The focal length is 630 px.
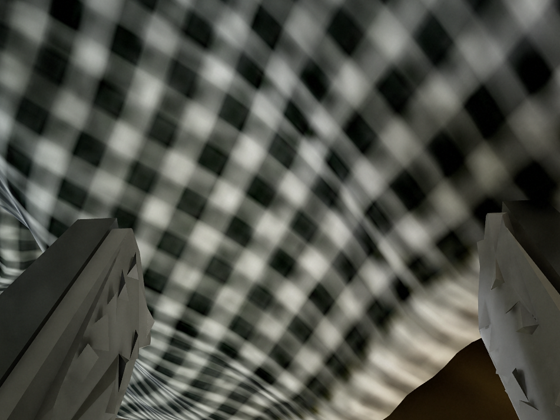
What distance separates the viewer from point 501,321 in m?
0.061

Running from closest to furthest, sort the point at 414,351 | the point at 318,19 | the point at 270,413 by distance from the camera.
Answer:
the point at 318,19
the point at 414,351
the point at 270,413

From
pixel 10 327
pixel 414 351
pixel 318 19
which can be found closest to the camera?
pixel 10 327

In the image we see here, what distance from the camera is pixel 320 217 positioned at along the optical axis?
0.345ft

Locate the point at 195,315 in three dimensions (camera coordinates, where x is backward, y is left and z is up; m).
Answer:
(-0.123, 0.017, -0.021)

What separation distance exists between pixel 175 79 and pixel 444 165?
4.5cm

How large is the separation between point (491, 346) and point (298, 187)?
48 millimetres

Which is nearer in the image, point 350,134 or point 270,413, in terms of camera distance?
point 350,134

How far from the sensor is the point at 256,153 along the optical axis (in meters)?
0.104

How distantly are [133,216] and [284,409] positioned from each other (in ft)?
0.204

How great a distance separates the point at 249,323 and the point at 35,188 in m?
0.046

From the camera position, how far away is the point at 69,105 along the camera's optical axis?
101mm

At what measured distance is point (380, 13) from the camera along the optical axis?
0.244 feet

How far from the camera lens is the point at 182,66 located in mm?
98

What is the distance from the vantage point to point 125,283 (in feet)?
0.212

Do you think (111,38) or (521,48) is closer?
(521,48)

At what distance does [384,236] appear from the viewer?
9.3 centimetres

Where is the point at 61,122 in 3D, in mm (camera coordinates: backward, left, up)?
(-102, 35, 14)

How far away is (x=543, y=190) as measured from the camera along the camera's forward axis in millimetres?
68

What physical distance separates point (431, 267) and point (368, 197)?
0.013 metres

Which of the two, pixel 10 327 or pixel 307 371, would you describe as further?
pixel 307 371

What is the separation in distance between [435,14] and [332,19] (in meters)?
0.015

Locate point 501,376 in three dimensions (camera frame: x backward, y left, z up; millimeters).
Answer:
(-62, -22, -17)
